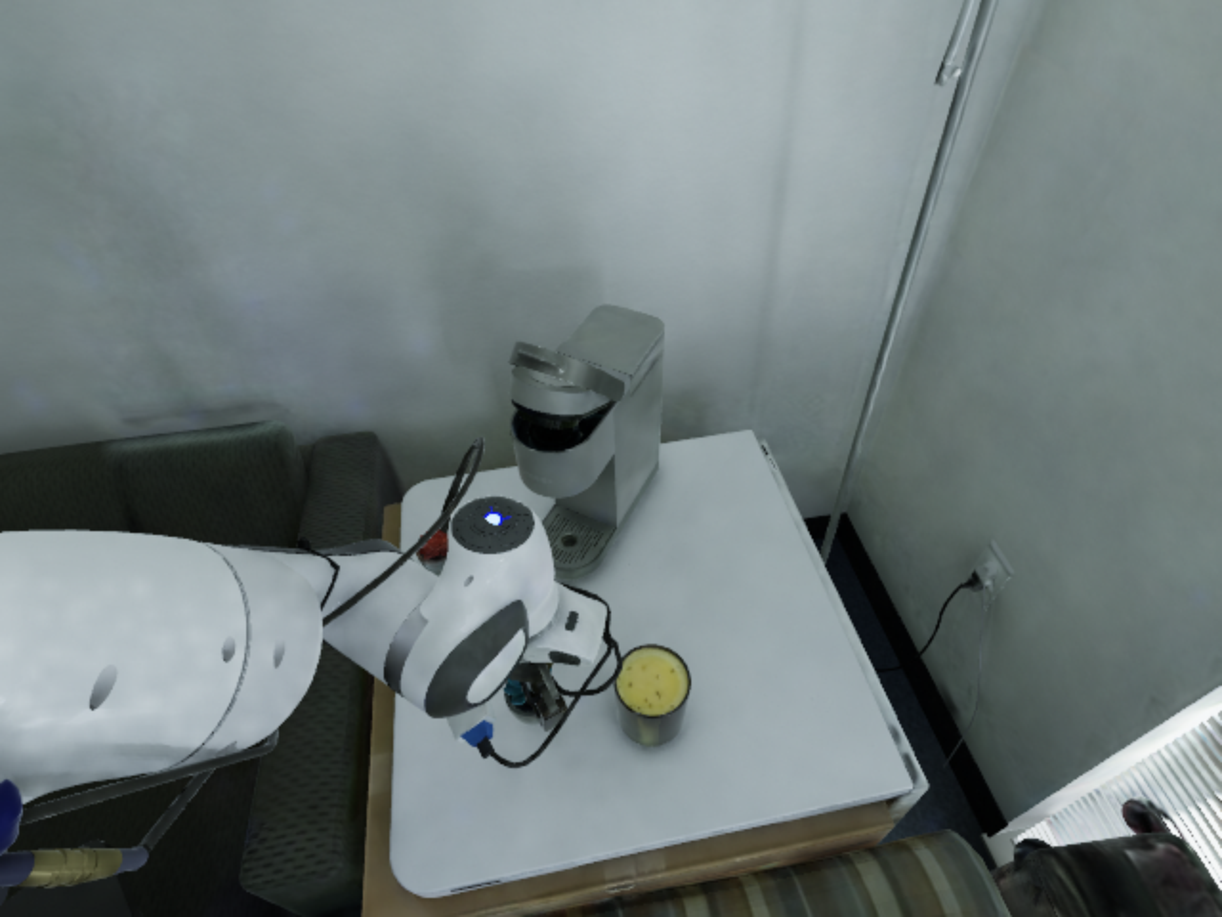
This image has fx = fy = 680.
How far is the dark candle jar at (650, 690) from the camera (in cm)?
82.1
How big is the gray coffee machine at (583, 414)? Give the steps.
True span ≈ 29.6 cm
Edge pixels: (580, 513), (587, 315)
Apparent span = √((587 - 580)² + (513 - 315)²) = 198 px
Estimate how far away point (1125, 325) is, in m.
0.866
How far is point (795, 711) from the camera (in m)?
0.854
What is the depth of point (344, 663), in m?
0.975
